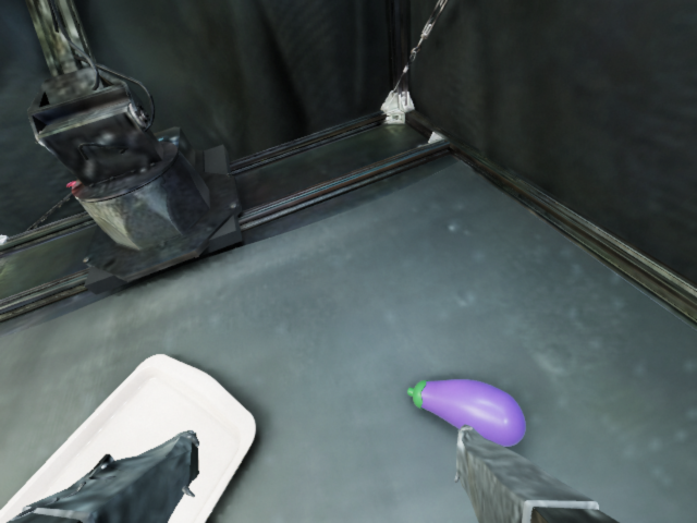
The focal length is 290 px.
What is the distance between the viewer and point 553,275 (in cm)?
28.0

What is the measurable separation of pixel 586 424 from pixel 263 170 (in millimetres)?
526

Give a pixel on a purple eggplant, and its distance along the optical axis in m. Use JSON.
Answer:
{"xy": [497, 423], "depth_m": 0.179}

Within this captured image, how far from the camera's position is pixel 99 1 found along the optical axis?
1.393ft

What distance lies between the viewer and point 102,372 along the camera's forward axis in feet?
0.968

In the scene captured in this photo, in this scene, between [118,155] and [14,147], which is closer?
[118,155]

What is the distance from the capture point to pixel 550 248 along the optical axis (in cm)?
30.0

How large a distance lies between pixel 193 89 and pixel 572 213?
600 millimetres

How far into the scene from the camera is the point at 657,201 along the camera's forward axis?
0.810 ft

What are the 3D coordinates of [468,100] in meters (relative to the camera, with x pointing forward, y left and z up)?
(0.412, -0.171, 0.229)

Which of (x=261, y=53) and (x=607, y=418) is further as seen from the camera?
(x=261, y=53)

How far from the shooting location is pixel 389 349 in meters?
0.259

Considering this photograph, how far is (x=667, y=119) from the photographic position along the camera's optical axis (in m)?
0.221

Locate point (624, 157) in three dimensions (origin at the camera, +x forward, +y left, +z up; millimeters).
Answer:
(257, -245, 92)

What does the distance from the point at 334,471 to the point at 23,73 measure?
673mm

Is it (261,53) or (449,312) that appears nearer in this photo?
(449,312)

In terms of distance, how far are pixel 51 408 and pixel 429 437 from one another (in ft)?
1.153

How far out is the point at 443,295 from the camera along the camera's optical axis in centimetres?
28.6
